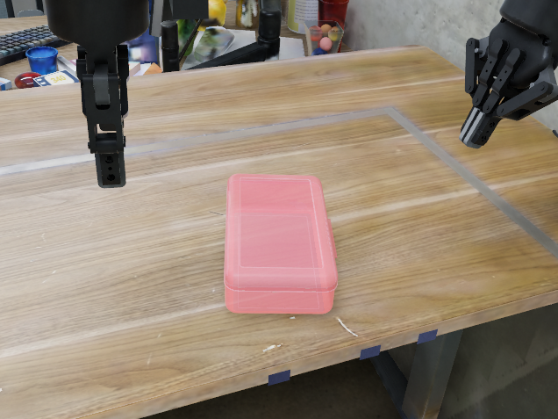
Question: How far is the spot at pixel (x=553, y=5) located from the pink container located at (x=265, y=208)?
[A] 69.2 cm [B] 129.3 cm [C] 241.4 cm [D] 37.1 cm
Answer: D

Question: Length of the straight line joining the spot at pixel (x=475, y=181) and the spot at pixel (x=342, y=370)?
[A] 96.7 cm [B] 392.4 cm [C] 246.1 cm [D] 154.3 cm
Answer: A

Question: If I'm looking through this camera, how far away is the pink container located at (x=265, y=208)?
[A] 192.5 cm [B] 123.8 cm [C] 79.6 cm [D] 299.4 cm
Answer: C

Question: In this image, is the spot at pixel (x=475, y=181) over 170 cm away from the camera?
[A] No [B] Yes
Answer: A

